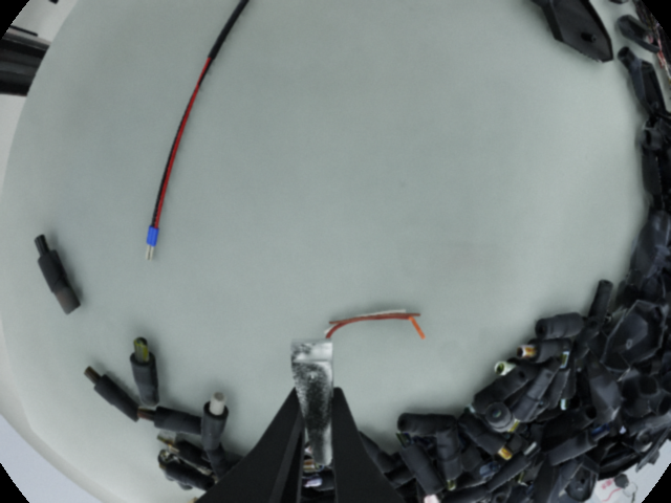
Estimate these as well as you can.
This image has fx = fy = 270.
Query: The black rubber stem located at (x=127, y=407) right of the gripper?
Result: no
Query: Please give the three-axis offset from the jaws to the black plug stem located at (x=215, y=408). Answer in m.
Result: left: 0.069 metres, down: 0.064 metres, forward: 0.030 metres
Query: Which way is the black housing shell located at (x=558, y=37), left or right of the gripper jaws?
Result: right
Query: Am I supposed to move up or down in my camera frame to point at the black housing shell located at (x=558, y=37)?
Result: up
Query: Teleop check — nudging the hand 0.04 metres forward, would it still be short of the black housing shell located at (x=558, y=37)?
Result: yes
